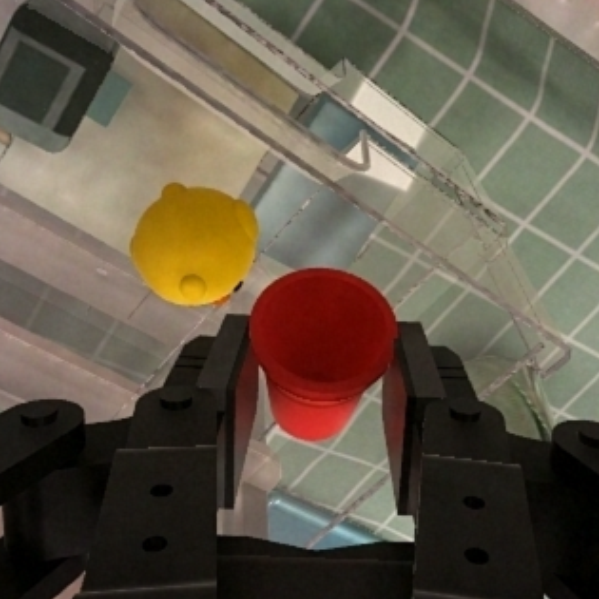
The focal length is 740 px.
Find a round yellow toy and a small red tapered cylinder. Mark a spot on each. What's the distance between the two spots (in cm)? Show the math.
Round yellow toy: pixel (200, 240), depth ≈ 19.4 cm
Small red tapered cylinder: pixel (347, 335), depth ≈ 16.0 cm
Offset across the image ≈ 4.3 cm
Depth offset = 19.4 - 16.0 = 3.4 cm
Distance = √(offset across the image² + depth offset²) = √(4.3² + 3.4²) = 5.5 cm
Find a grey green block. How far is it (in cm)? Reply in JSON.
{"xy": [42, 90], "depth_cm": 17.4}
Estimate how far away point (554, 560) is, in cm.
10.6
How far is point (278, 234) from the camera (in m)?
0.225
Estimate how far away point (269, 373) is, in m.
0.136
